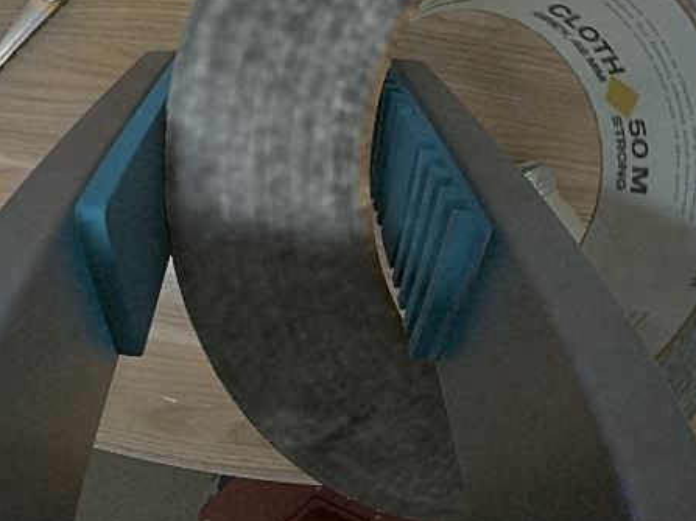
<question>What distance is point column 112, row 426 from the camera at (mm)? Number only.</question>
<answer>311</answer>
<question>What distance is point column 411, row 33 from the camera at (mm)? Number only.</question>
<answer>292</answer>
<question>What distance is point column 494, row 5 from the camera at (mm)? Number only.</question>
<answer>96</answer>
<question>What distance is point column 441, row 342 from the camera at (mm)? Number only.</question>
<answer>50</answer>
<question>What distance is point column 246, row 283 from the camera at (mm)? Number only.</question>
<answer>59</answer>
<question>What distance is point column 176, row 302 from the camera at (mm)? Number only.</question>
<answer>301</answer>
